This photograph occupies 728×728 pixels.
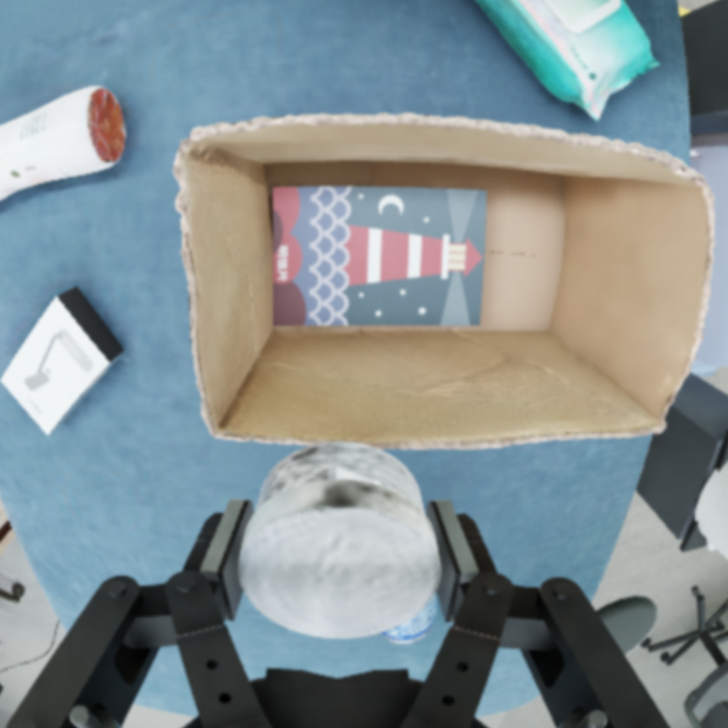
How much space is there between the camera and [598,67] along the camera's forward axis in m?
0.235

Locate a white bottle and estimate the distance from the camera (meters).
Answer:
(83,139), 0.226 meters

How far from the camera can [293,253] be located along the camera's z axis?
0.294 meters

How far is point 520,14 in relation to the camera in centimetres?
22.9

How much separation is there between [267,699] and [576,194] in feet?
1.089

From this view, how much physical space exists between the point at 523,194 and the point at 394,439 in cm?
21.3

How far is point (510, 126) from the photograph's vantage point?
15.0cm

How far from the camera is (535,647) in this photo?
0.338 feet

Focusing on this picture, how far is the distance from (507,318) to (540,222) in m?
0.077

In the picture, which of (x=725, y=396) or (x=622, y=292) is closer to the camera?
(x=622, y=292)

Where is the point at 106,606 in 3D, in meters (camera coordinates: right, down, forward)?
(-0.064, 0.062, 0.091)

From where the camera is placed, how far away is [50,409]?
0.322m

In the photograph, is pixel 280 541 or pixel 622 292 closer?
pixel 280 541

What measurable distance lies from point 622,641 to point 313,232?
4.280ft

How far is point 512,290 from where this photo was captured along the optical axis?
32.7 centimetres

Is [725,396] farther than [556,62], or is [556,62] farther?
[725,396]

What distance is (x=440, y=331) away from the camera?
13.16 inches

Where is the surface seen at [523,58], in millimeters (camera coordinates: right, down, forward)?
(118, -217, 262)
